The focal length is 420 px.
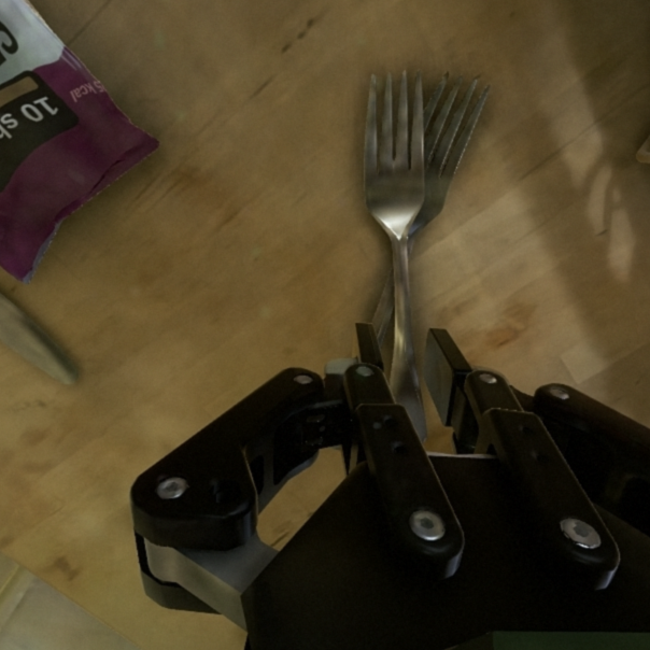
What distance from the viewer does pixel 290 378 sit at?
11.8cm

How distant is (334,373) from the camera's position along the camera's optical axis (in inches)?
5.26

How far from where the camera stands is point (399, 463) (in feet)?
0.275

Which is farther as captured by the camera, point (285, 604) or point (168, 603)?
point (168, 603)

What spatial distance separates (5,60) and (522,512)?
0.194m

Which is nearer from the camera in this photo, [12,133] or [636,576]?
[636,576]

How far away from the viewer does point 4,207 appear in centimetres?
16.4

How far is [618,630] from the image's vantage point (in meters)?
0.063

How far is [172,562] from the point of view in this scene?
3.16 inches

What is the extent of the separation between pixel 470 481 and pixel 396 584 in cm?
3.1

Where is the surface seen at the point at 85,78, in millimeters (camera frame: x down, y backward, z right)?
(-84, -140, -82)

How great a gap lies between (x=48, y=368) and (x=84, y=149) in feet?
0.414

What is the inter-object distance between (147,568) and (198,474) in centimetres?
2.2

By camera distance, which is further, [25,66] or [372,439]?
[25,66]

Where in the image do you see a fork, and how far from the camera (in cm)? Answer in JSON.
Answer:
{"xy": [382, 198], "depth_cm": 18.7}

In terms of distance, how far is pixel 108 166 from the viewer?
16.2 cm

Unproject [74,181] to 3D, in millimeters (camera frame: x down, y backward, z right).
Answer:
(-56, -161, -98)

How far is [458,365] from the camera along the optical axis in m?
0.138
